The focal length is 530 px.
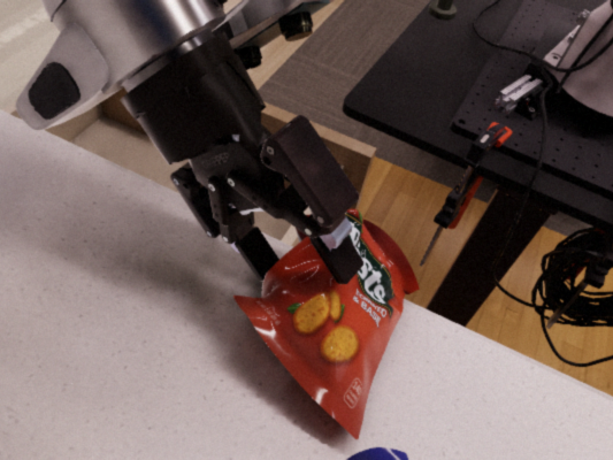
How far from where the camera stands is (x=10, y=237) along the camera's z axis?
1.328 feet

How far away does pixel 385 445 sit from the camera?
1.128 ft

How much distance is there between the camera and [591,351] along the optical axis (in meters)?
1.428

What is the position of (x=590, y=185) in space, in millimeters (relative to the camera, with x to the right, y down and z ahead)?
(359, -56, 676)

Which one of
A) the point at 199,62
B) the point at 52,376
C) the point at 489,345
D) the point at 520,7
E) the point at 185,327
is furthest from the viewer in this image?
the point at 520,7

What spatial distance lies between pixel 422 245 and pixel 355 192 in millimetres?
1326

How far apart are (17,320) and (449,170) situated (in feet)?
5.326

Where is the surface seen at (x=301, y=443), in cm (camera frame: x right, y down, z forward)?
(-0.3, 13.7, 33.7)

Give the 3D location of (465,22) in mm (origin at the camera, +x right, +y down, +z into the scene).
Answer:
(274, -359, 917)

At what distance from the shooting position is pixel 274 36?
0.366 m

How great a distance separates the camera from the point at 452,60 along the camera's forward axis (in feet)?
2.740

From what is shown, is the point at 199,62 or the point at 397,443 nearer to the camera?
the point at 199,62

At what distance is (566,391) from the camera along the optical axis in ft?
1.266

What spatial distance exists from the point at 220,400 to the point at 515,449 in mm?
199

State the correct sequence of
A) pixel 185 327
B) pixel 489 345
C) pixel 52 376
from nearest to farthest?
pixel 52 376, pixel 185 327, pixel 489 345

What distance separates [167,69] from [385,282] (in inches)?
8.41

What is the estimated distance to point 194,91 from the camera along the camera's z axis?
289 millimetres

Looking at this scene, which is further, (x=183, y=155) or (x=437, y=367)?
(x=437, y=367)

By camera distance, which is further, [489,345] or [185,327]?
[489,345]

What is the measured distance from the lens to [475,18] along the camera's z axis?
904mm

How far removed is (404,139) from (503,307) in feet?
3.061

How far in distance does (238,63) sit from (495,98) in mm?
550

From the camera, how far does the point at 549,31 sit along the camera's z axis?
2.676 feet
